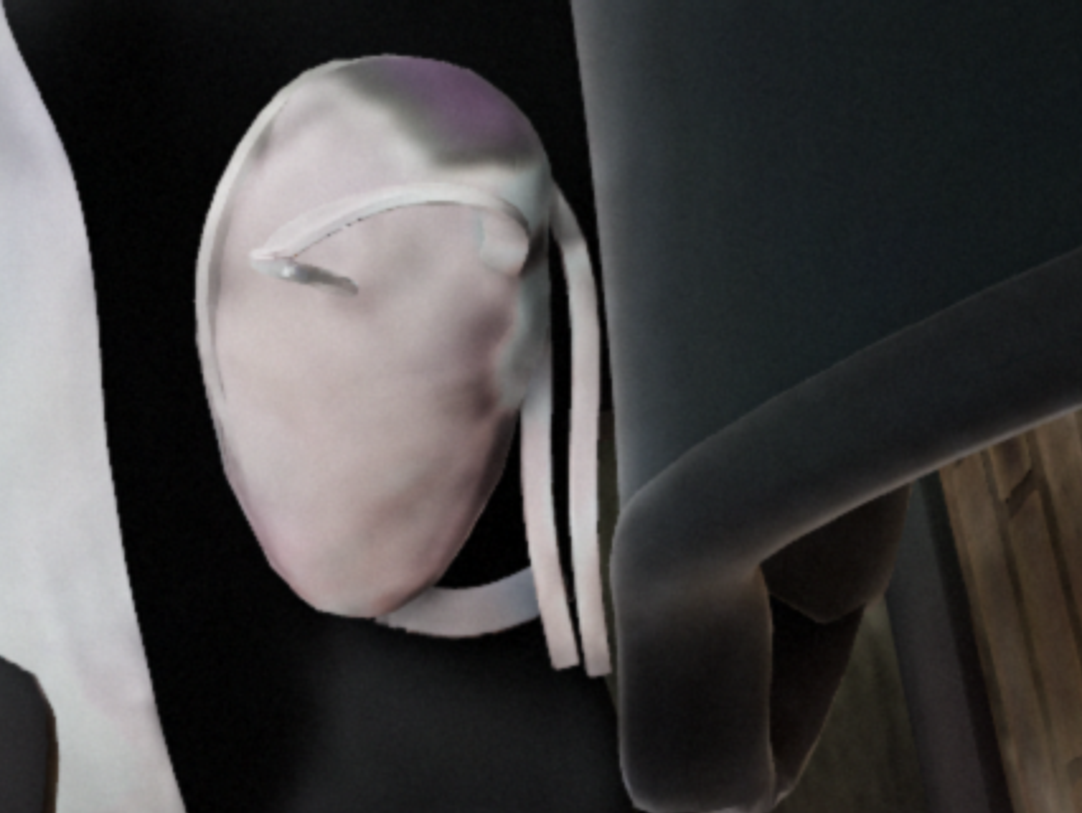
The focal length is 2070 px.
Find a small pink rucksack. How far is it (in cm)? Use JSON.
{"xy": [346, 184], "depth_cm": 57.8}
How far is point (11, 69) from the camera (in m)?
0.553
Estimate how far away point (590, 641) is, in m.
0.662
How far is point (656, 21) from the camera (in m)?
0.508
